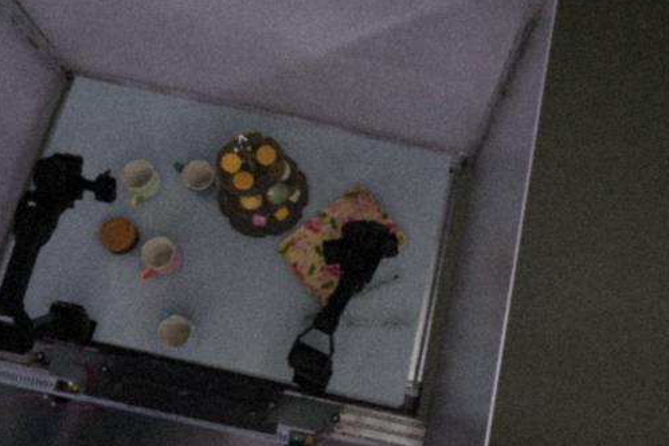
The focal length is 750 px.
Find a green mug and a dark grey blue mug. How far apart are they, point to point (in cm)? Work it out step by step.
Green mug: pixel (130, 175), depth ≈ 203.1 cm
Dark grey blue mug: pixel (199, 169), depth ≈ 204.3 cm
Gap in the image plane ≈ 18.2 cm
Depth gap = 204.3 − 203.1 = 1.2 cm
Distance = √(gap in the image plane² + depth gap²) = √(18.2² + 1.2²) = 18.2 cm
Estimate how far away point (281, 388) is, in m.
1.956
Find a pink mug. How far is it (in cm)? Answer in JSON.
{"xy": [160, 257], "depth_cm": 201.3}
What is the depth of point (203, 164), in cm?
201.2
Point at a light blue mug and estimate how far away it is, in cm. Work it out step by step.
Pixel: (184, 337)
Edge pixels: (159, 324), (195, 342)
Apparent size = √((195 − 159)² + (342 − 324)²) = 40 px
Actual size ≈ 9.8 cm
Depth = focal length × actual size ÷ apparent size = 750 × 9.8 ÷ 40 = 183.8 cm
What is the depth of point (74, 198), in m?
1.678
